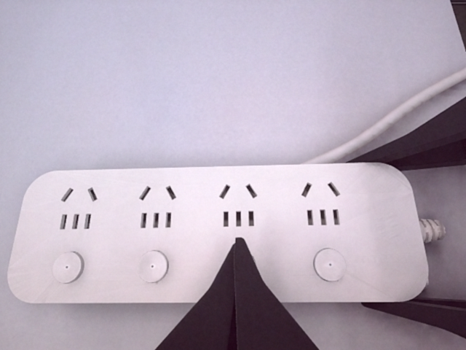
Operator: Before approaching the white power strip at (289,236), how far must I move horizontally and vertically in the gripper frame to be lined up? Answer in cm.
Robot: 2.5 cm right, 1.2 cm down
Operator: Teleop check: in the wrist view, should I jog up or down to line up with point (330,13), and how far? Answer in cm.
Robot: 8.3 cm up
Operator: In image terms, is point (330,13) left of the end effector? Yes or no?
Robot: no
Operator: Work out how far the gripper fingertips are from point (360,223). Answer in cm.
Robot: around 6.5 cm
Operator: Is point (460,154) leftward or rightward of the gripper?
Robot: right
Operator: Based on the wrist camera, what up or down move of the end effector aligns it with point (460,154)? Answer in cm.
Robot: 1.7 cm up
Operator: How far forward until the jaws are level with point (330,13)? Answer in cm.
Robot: around 16.9 cm
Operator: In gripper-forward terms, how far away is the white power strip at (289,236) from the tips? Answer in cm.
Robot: around 2.3 cm
